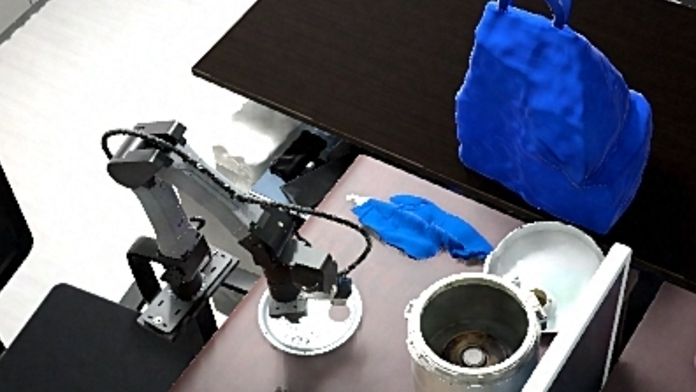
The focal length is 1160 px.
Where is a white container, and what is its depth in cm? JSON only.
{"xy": [463, 373], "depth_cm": 178.9}
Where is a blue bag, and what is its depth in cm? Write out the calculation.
Position in the image: (526, 136)
Endpoints: (471, 53), (651, 137)
Span in the image = √((651 - 471)² + (137 - 53)²) = 199 px
Real span ≈ 36.2 cm
Depth = focal length · real span / span in the image = 1160 · 36.2 / 199 = 211.0 cm
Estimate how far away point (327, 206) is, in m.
2.276
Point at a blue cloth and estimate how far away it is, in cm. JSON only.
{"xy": [422, 220], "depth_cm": 219.4}
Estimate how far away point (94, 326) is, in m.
2.545
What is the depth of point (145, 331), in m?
2.520
